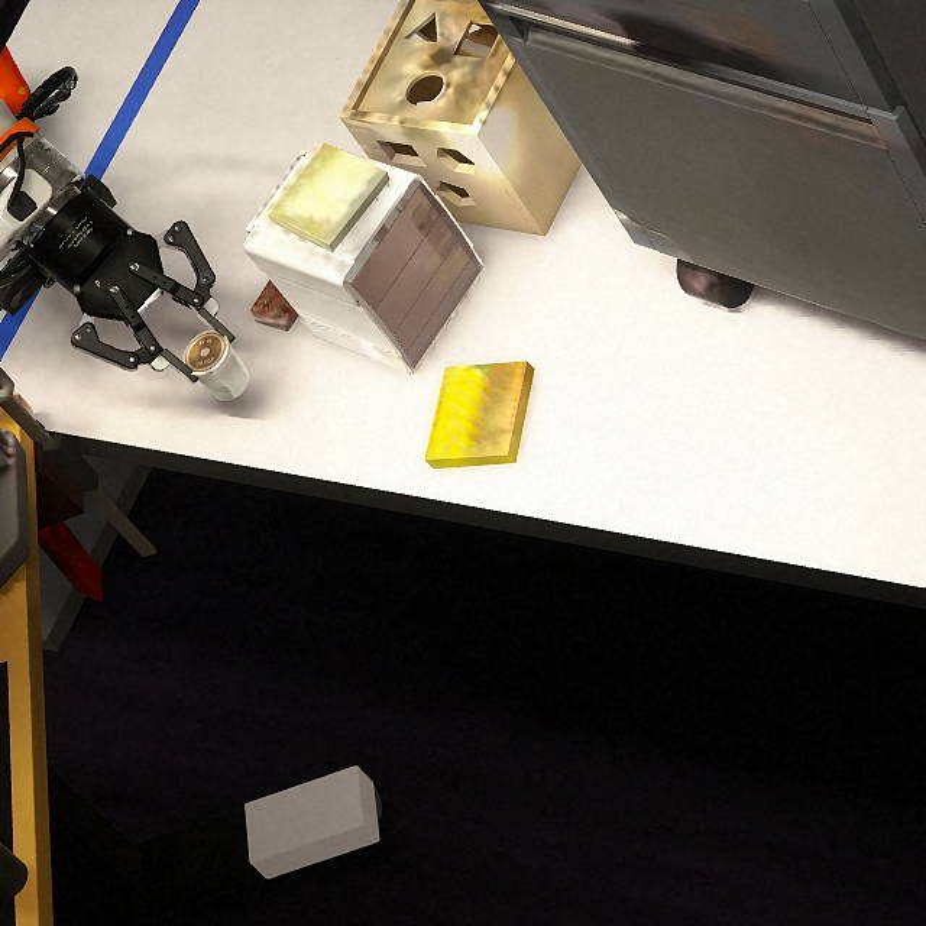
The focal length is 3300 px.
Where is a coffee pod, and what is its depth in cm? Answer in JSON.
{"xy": [217, 353], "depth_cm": 271.2}
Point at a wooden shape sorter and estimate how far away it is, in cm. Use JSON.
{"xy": [472, 81], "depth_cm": 268.5}
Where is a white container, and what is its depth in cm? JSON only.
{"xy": [440, 256], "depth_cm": 269.2}
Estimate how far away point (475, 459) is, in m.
2.638
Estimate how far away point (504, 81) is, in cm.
266.2
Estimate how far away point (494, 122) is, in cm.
265.9
